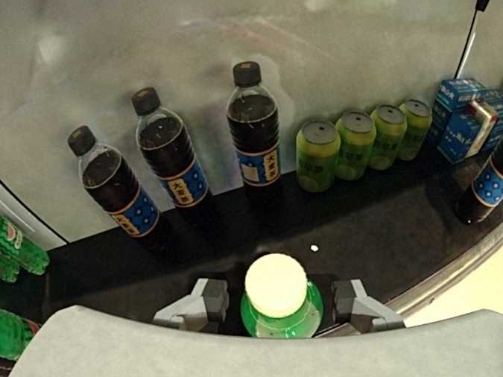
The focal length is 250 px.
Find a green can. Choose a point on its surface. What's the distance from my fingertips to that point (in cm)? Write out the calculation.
Where the fingertips would meet: pixel (279, 290), depth ≈ 13.1 cm
Green can: pixel (318, 154), depth ≈ 35.4 cm
Ahead = object depth - fingertip depth = 35.4 - 13.1 = 22.3 cm
Right of the fingertips ≈ 4.9 cm
Down from the fingertips ≈ -10.2 cm
Distance = sqrt(ahead^2 + right^2 + down^2) = sqrt(22.3^2 + 4.9^2 + (-10.2)^2) = 25.0 cm
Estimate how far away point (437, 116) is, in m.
0.464
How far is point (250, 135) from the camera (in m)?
0.284
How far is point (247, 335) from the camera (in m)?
0.297
